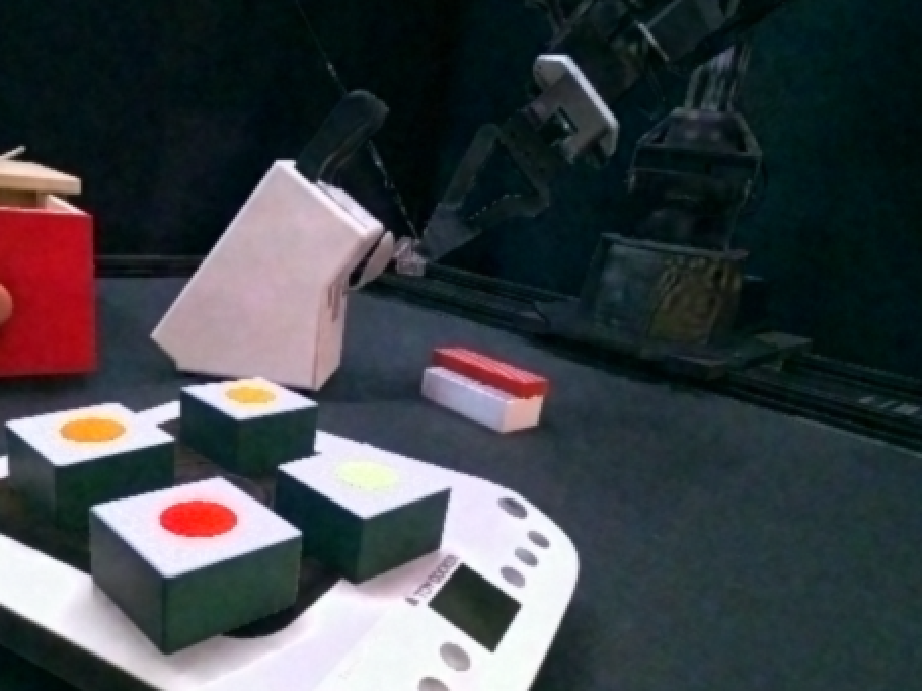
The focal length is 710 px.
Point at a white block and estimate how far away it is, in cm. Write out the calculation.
Position in the image: (288, 313)
Opposite edges: (225, 376), (352, 199)
Size in pixels = sqrt((352 - 225)^2 + (376 - 199)^2) = 218 px
Physical size ≈ 13.2 cm
Depth = focal length * physical size / size in pixels = 710 * 13.2 / 218 = 43.0 cm
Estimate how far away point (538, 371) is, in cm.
57.3
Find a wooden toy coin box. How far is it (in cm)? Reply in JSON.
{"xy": [19, 252], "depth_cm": 36.4}
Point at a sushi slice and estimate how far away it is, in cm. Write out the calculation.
Position in the image: (110, 454)
Opposite edges: (10, 480), (174, 451)
Size in pixels = sqrt((174 - 10)^2 + (480 - 451)^2) = 167 px
Physical size ≈ 5.0 cm
Depth = focal length * physical size / size in pixels = 710 * 5.0 / 167 = 21.3 cm
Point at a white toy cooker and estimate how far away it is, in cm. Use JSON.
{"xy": [467, 653], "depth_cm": 17.8}
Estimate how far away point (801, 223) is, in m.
0.73
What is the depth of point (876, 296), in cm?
69.0
